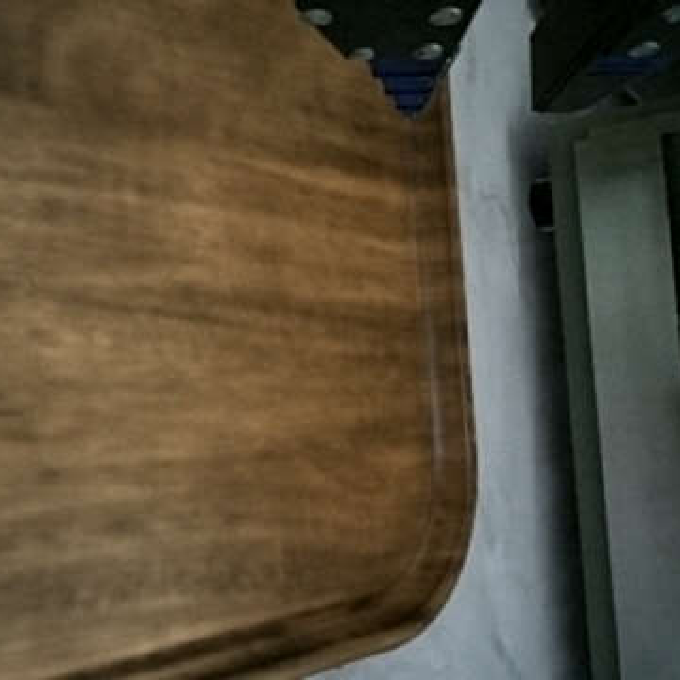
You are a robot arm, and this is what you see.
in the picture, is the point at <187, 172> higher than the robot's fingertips no
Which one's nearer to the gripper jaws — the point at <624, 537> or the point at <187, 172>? the point at <187, 172>
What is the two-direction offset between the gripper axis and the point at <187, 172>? left 5.5 cm; up 1.6 cm
